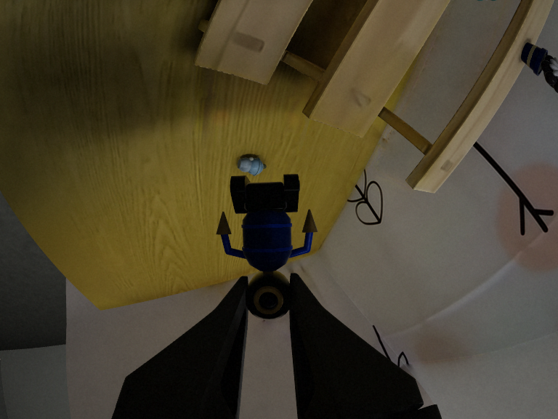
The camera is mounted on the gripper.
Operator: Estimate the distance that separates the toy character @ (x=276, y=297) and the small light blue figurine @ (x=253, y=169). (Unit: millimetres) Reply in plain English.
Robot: I get 205 mm.
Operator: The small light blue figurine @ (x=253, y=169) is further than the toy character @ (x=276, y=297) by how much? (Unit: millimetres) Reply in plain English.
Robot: Close to 185 mm.
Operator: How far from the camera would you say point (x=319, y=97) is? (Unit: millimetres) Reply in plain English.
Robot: 138 mm.
